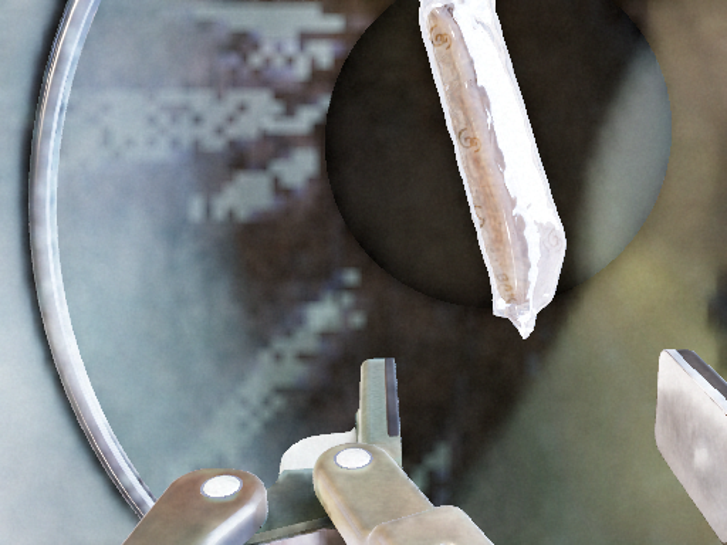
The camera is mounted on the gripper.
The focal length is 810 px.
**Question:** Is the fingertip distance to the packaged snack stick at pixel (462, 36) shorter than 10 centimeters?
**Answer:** No

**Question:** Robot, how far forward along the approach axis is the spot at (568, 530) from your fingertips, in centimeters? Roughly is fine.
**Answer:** 8

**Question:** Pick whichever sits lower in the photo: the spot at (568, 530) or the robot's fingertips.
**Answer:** The spot at (568, 530)

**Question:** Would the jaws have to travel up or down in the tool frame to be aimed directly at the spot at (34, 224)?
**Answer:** up

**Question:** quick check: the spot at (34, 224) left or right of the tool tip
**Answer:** left

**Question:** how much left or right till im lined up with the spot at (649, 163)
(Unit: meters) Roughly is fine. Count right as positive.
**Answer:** 0.10

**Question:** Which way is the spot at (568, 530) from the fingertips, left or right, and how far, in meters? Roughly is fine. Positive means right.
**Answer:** 0.04

